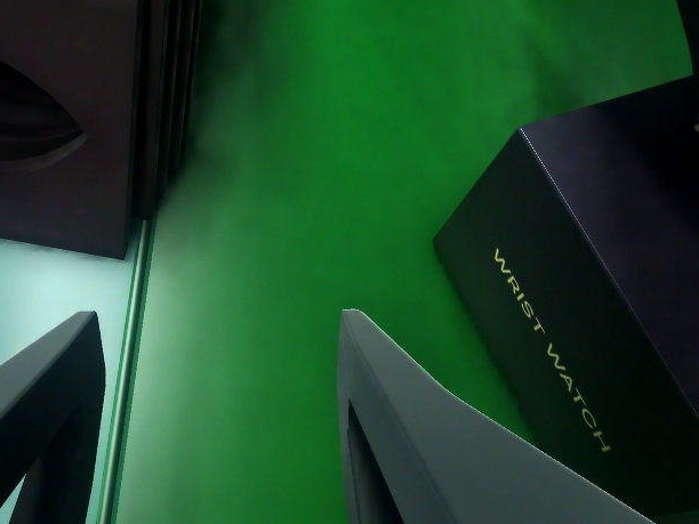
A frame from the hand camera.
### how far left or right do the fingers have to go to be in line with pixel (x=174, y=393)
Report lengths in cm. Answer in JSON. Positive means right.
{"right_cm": -1.9}

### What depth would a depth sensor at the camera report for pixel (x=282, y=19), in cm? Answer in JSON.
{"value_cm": 28.2}

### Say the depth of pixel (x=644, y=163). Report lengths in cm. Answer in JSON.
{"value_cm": 18.8}

